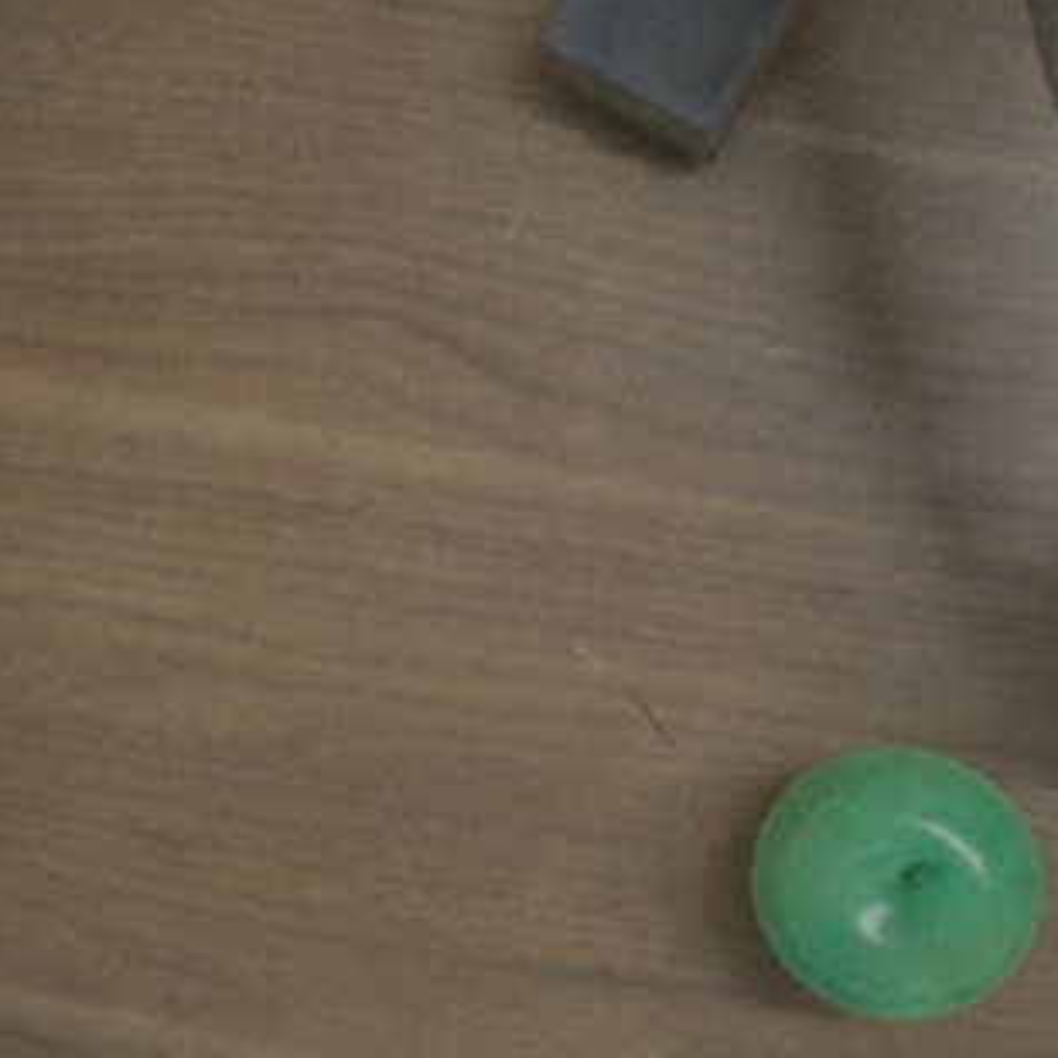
Can you estimate how wide the green apple near (902, 871) actually is? Reply in plain English.
Looks like 7.3cm.
How far is the green apple near (902, 871) from where the picture was taken? Reply in plain English.
Close to 60.9cm.
